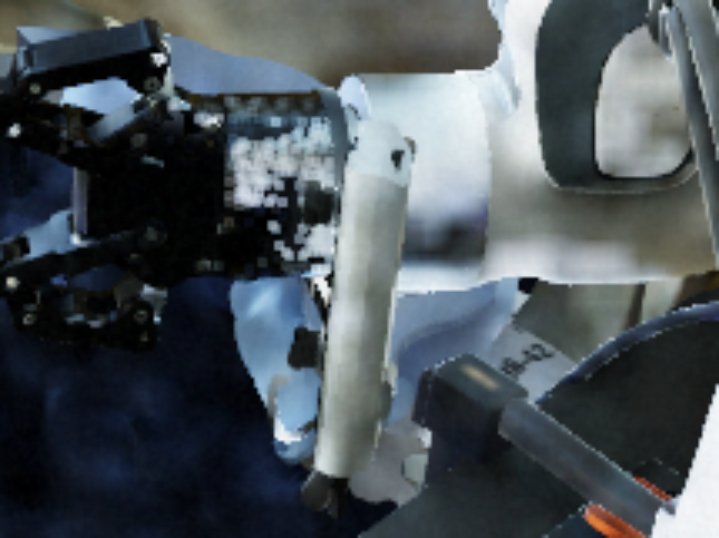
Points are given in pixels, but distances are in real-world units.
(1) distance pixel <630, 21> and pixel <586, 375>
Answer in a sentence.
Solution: The actual distance between pixel <630, 21> and pixel <586, 375> is close to 0.142 m.
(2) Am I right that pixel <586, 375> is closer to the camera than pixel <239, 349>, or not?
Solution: Yes
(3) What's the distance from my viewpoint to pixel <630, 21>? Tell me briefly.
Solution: The camera's distance to pixel <630, 21> comes out to 0.944 m.
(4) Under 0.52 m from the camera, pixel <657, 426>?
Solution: No
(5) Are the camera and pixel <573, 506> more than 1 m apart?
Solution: No
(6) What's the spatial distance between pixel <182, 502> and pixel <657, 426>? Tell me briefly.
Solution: Pixel <182, 502> and pixel <657, 426> sit about 0.372 m from each other.
